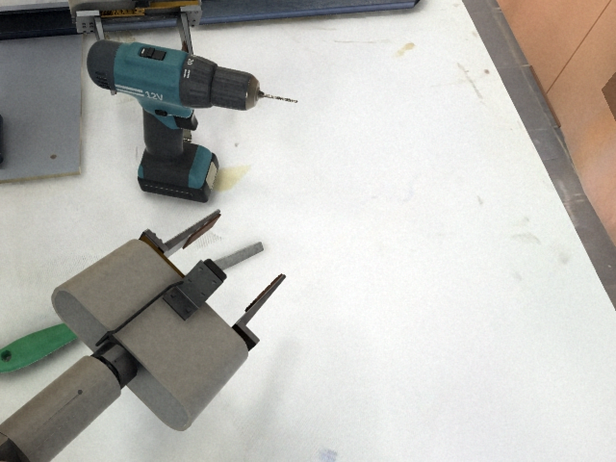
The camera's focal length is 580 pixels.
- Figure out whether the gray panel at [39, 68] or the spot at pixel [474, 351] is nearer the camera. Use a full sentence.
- Of the spot at pixel [474, 351] and the gray panel at [39, 68], the one in front from the camera's view is the spot at pixel [474, 351].
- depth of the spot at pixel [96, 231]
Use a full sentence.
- The estimated depth of the spot at pixel [96, 231] from the camera is 69.6 cm.
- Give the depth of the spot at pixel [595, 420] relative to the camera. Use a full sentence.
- The spot at pixel [595, 420] lies at roughly 60.8 cm from the camera.
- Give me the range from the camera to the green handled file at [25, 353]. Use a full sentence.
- Along the camera's viewing axis, the green handled file at [25, 353] is 58.9 cm out.
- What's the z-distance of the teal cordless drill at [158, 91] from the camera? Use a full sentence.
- Seen from the camera, the teal cordless drill at [158, 91] lies at a depth of 57.4 cm.
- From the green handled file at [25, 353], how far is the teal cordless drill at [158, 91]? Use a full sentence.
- From the green handled file at [25, 353] to the teal cordless drill at [158, 91] it is 29.6 cm.
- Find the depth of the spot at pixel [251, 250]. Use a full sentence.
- The camera is separated from the spot at pixel [251, 250] by 68.7 cm.
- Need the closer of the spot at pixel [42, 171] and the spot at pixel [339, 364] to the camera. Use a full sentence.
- Of the spot at pixel [42, 171] and the spot at pixel [339, 364], the lower depth value goes to the spot at pixel [339, 364].
